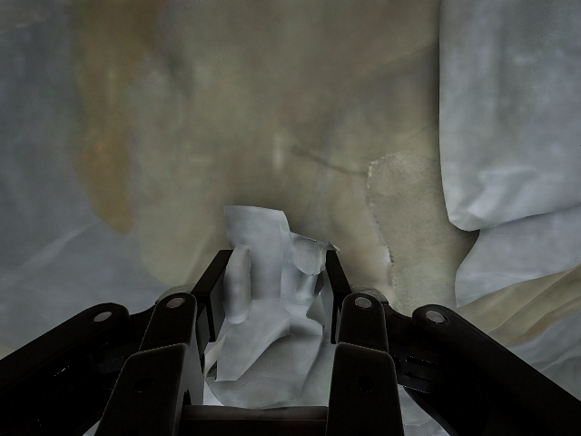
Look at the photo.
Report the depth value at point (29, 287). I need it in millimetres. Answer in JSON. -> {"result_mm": 141}
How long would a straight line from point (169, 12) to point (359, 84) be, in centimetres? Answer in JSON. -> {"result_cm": 8.1}
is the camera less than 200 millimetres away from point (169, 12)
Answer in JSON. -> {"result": true}
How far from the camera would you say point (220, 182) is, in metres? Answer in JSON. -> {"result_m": 0.124}
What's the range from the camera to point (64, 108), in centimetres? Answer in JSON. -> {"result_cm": 10.3}
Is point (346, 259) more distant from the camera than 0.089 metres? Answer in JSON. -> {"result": true}
